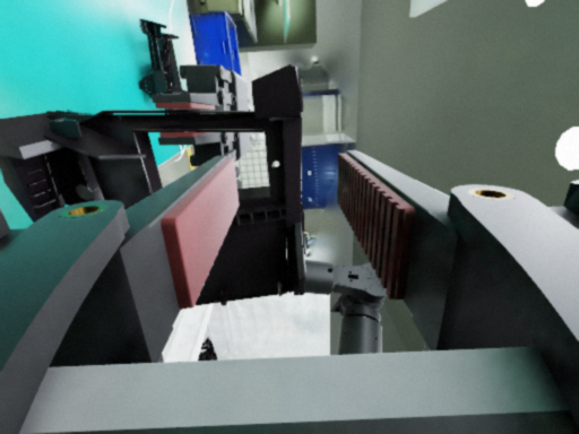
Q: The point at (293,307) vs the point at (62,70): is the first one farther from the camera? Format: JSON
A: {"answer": true}
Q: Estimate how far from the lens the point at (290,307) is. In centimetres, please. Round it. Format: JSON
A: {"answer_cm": 174}
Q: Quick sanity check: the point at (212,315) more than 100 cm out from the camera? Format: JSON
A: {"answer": true}
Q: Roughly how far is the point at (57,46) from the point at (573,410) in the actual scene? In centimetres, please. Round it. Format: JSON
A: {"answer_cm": 63}
